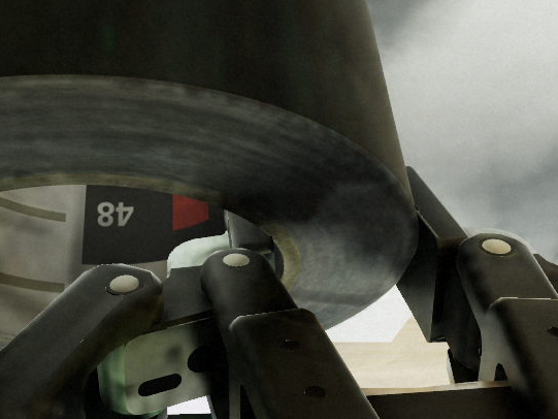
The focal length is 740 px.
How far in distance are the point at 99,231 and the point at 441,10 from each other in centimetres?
10.9

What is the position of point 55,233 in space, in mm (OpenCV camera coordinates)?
(-58, 6, 190)

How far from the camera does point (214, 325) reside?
119 mm

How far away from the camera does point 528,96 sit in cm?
24.2

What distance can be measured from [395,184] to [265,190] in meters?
0.02

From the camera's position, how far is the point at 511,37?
8.39 inches

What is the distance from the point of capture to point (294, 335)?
98 millimetres

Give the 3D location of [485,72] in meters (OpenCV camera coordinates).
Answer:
(0.062, -0.042, 0.228)

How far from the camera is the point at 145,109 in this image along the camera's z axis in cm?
10.0

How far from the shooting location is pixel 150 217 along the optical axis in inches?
7.78

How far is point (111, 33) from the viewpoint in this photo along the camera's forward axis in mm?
98

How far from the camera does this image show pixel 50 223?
190mm

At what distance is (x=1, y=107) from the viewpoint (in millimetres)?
96

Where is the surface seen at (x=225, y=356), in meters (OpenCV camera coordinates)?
(-0.009, 0.023, 0.123)
